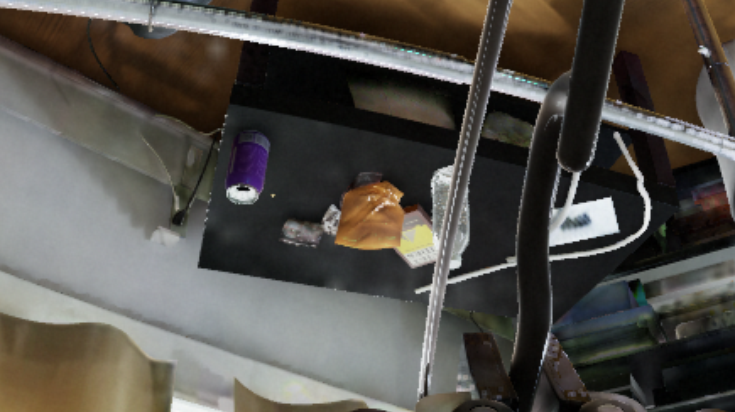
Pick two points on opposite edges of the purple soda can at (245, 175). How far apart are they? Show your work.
Physical size ~ 13.0 cm
Edge pixels: (240, 204), (253, 130)
Size in pixels = sqrt((253 - 240)**2 + (204 - 130)**2) = 75 px
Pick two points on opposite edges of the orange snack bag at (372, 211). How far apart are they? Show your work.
Physical size ~ 12.6 cm
Edge pixels: (366, 249), (377, 182)
Size in pixels = sqrt((377 - 366)**2 + (249 - 182)**2) = 68 px
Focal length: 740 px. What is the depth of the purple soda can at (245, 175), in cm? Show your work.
Depth = focal length * physical size / size in pixels = 740 * 13.0 / 75 = 128.3 cm
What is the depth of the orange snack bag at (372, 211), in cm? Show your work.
Depth = focal length * physical size / size in pixels = 740 * 12.6 / 68 = 137.1 cm
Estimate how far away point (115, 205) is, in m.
1.665
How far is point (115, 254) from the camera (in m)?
1.620
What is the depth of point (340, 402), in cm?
162.7
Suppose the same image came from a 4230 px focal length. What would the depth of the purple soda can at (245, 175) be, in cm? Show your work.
Depth = focal length * physical size / size in pixels = 4230 * 13.0 / 75 = 733.2 cm
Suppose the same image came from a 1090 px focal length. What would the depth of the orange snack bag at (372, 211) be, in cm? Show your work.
Depth = focal length * physical size / size in pixels = 1090 * 12.6 / 68 = 202.0 cm
